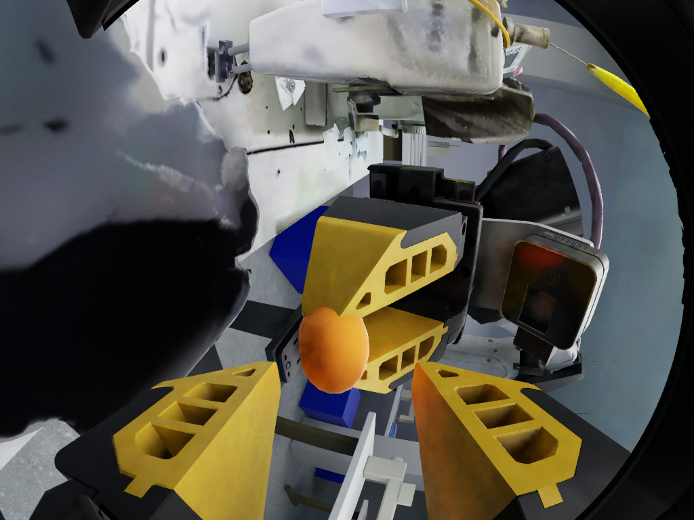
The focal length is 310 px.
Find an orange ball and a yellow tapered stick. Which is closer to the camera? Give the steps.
Orange ball: at (339, 356), depth ~ 8.9 cm
Yellow tapered stick: at (617, 85), depth ~ 13.2 cm
Comparison: 8.9 < 13.2
Closer: orange ball
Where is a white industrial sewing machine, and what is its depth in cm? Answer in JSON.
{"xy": [371, 74], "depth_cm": 17.4}
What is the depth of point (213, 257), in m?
0.24
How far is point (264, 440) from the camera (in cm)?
7.5
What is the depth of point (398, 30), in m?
0.15
